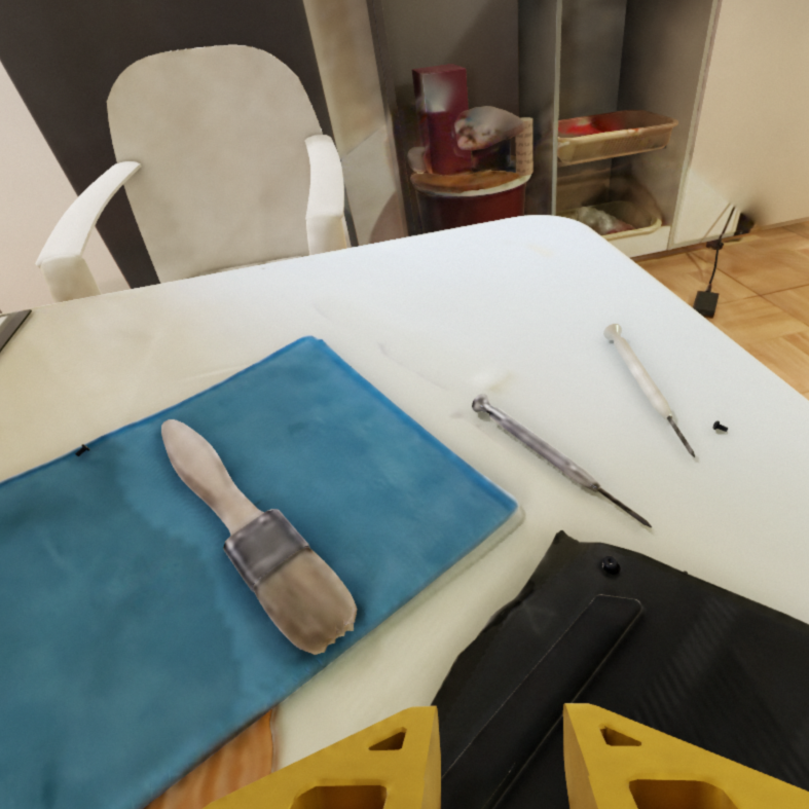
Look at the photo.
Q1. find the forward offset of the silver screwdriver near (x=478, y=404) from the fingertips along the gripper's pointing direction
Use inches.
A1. Still 7.1 inches.

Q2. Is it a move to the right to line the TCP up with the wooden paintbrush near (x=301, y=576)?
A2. No.

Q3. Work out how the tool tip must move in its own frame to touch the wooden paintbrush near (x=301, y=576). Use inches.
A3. It's 2.6 inches to the left, 1.4 inches down and 3.6 inches forward.

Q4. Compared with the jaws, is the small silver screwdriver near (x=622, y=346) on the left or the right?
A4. Right, that's it.

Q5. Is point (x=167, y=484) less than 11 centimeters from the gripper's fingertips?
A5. No.

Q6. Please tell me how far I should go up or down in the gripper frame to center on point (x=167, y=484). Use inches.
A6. The up/down offset of point (x=167, y=484) from the tool axis, in the end effector's frame, is 0.9 inches down.

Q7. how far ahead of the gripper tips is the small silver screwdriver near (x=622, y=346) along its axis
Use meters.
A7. 0.218 meters.

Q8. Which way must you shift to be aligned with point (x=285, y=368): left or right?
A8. Confirmed: left.

